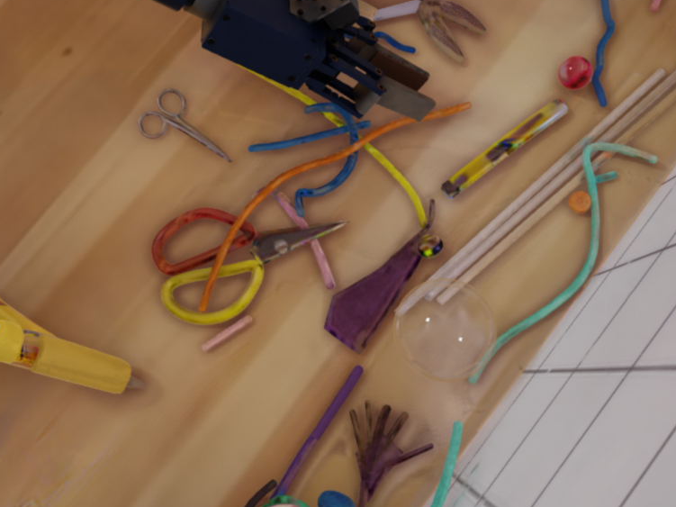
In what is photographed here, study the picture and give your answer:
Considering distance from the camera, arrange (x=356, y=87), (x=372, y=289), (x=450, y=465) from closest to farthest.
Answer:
(x=450, y=465) → (x=356, y=87) → (x=372, y=289)

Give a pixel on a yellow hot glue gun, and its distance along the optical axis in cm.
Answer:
(30, 346), 61.5 cm

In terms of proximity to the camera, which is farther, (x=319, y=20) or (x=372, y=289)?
(x=372, y=289)

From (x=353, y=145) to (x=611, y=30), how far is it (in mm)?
252

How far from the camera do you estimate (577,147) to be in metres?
0.704

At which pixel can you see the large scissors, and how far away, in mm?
[272,241], 690 mm

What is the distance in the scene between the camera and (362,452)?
26.20 inches

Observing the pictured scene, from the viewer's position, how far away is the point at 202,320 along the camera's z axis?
0.679 m

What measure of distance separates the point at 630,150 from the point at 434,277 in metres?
0.199

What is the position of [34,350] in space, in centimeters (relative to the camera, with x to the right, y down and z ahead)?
(-22.7, 7.2, 61.6)

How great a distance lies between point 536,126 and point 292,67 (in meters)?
0.232

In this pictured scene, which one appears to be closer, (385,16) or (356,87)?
(356,87)

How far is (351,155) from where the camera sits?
0.702 metres

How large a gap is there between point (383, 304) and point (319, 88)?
0.613 feet

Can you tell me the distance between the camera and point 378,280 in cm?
68.6

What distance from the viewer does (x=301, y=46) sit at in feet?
1.907

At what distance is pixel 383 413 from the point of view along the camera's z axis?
66.8cm

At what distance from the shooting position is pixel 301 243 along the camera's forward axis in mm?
690

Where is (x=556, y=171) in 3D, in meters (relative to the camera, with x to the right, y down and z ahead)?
(0.186, -0.070, 0.702)
